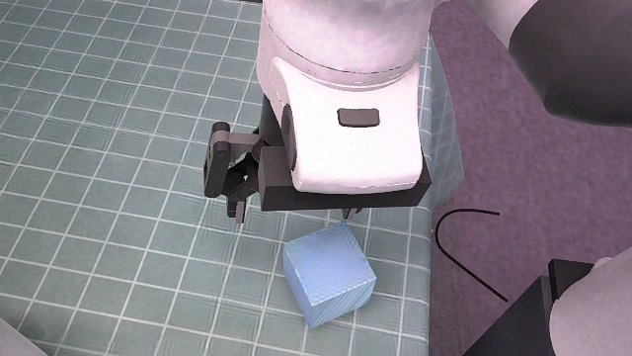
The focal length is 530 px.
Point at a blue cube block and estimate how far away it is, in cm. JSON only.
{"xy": [330, 289], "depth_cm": 50.5}
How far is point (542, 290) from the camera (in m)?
0.588
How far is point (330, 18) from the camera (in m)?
0.238
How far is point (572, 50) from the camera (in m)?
0.206
